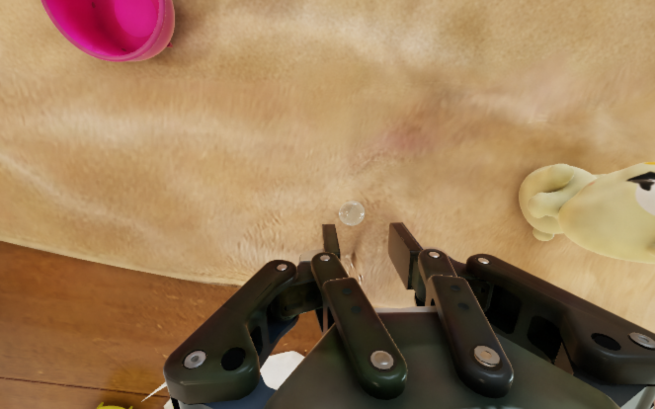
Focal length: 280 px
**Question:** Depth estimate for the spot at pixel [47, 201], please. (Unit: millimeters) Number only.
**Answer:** 199

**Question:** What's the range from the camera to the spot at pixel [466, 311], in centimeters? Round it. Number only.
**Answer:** 8

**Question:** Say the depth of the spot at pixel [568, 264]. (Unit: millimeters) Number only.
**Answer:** 228

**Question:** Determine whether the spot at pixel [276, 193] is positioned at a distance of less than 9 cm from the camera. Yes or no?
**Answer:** No

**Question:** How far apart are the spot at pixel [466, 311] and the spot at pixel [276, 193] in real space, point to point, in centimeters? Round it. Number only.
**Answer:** 15

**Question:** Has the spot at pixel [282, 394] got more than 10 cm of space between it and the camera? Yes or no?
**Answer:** No

